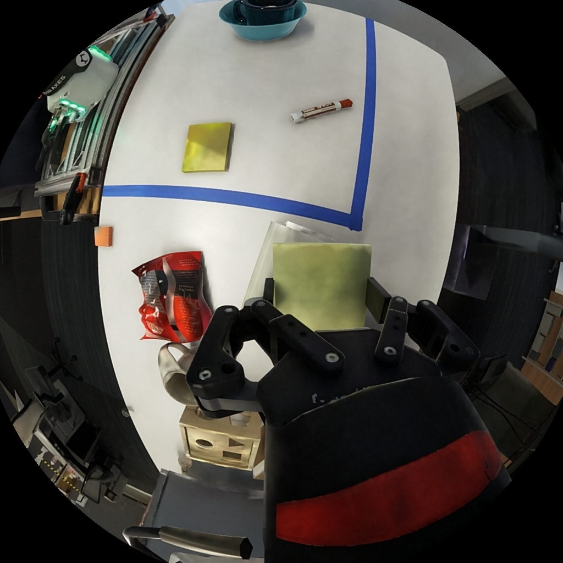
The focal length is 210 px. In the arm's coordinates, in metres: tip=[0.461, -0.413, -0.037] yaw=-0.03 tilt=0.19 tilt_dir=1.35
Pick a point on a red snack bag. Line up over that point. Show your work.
Red snack bag: at (169, 315)
Spot straight below the gripper: (311, 273)
Error right in the picture ≈ -0.204 m
Error up in the picture ≈ -0.076 m
Picture right, in the arm's axes = (cos(yaw), sin(yaw)) = (cos(-0.03), sin(-0.03)) = (1.000, -0.030)
Picture up, in the arm's axes = (-sin(yaw), cos(yaw)) = (0.030, 1.000)
Move = error right × picture right + error up × picture up = -0.204 × (1.000, -0.030) + (-0.076) × (0.030, 1.000) = (-0.206, -0.070) m
New position = tip + move = (0.461, -0.413) + (-0.206, -0.070) = (0.255, -0.483) m
Distance to move = √((-0.206)² + (-0.070)²) = 0.218 m
Lined up to begin with (within 0.02 m)? 0.218 ≥ 0.02, so no
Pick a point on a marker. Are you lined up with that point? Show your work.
Marker: at (325, 109)
Spot straight below the gripper: (311, 273)
Error right in the picture ≈ 0.051 m
Error up in the picture ≈ 0.262 m
Picture right, in the arm's axes = (cos(yaw), sin(yaw)) = (cos(-0.03), sin(-0.03)) = (1.000, -0.030)
Picture up, in the arm's axes = (-sin(yaw), cos(yaw)) = (0.030, 1.000)
Move = error right × picture right + error up × picture up = 0.051 × (1.000, -0.030) + 0.262 × (0.030, 1.000) = (0.059, 0.260) m
New position = tip + move = (0.461, -0.413) + (0.059, 0.260) = (0.520, -0.153) m
Distance to move = √(0.059² + 0.260²) = 0.267 m
Lined up (within 0.02 m)? 0.267 ≥ 0.02, so no
